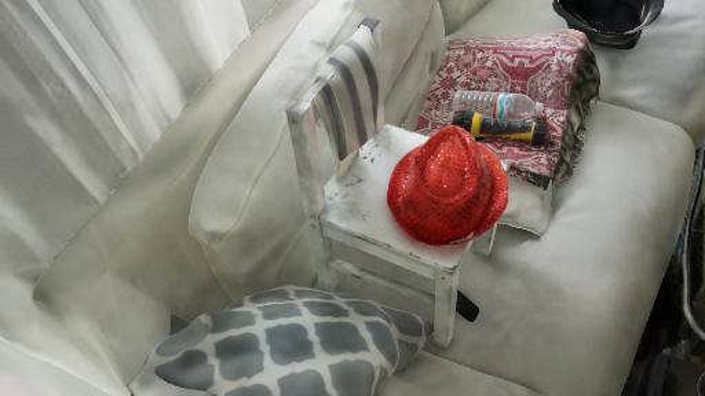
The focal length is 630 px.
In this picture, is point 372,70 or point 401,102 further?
point 401,102

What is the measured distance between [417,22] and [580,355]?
0.82m

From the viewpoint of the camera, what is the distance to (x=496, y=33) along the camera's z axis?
5.470 feet

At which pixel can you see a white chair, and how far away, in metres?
(366, 216), 1.099 metres

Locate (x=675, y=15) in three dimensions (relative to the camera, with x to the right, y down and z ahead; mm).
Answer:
(813, -459, 1582)

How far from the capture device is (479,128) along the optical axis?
137.4cm

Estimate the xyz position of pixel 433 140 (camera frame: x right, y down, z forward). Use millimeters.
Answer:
(137, -97, 1068)

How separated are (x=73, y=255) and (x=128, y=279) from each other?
0.364 feet

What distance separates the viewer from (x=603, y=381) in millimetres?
1130

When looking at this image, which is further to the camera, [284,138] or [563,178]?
[563,178]

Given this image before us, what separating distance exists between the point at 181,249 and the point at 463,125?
0.66 metres

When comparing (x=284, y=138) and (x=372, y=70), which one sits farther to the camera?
(x=284, y=138)

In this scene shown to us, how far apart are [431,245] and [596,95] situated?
68.9cm

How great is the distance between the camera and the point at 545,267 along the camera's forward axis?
124.1 cm

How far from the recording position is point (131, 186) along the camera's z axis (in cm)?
124.6

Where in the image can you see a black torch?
(460,117)

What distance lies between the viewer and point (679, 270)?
1707mm

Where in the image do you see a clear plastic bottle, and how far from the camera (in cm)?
(519, 105), 137.0 cm

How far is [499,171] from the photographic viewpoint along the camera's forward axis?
1.14 m

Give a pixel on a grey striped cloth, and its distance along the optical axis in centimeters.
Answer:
[350, 84], 100.4 centimeters

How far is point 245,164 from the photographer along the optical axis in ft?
3.77

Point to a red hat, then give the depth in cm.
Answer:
(423, 189), 102.2 cm
